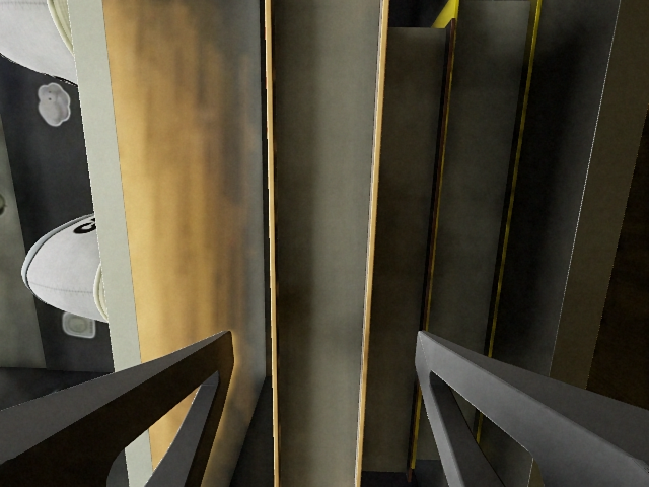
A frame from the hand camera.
> whether point 415,16 is farther from the viewer than point 575,380
True or false?
true
> Camera distance of point 38,373? Use inches.
18.1
> What distance separates point 441,380 from the camera? Use inches.
3.9
> I need to know: is point 322,473 over 9 inches from the camera? True or false?
false
> i need the depth for point 215,170
Use inches.
9.6
> Work out how far point 216,446 is from the camera's viewpoint. Use inches.
10.3
> Estimate how far point 441,380 lies from point 215,170 in the physical scene. Use inches.
8.4
